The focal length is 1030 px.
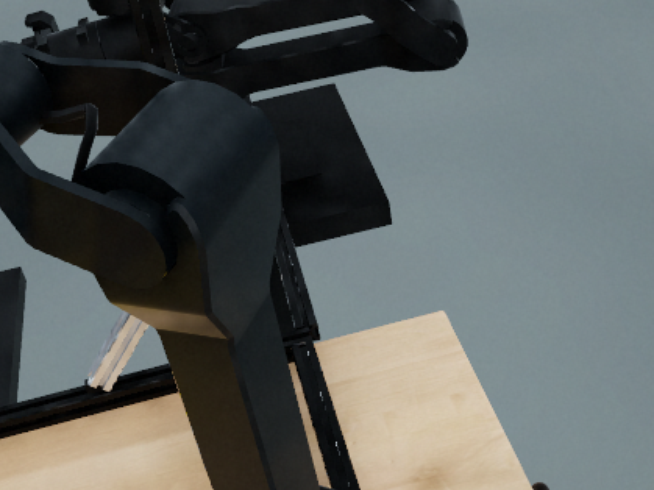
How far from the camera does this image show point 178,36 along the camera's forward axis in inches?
40.08

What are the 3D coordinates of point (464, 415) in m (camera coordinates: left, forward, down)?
(-0.110, 0.826, 0.136)

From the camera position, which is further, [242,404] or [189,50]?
[189,50]

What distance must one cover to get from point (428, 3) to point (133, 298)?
74.4 cm

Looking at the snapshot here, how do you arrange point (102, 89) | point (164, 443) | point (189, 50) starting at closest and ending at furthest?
1. point (102, 89)
2. point (164, 443)
3. point (189, 50)

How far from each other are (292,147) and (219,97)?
0.777 metres

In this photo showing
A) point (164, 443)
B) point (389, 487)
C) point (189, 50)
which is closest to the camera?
point (389, 487)

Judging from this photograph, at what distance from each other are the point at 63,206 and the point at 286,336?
22.01 inches

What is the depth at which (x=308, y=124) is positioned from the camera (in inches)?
48.89

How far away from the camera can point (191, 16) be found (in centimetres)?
101.9

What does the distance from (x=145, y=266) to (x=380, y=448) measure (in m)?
0.489

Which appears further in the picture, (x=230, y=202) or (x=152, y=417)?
(x=152, y=417)

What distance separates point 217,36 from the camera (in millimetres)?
1032

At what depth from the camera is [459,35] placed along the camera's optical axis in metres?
1.033

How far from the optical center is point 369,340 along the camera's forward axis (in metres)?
0.913

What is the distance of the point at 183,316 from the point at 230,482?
0.114 meters

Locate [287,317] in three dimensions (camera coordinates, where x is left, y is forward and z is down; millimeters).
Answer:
(53, 1404, 99)

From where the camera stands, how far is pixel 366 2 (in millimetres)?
1017

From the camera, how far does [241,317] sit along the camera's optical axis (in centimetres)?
40.5

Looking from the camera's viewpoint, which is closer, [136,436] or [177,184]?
[177,184]

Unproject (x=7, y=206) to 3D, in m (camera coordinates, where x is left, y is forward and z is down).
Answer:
(0.119, 0.381, -0.014)

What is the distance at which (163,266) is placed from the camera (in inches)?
14.00

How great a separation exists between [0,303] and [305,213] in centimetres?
33.0
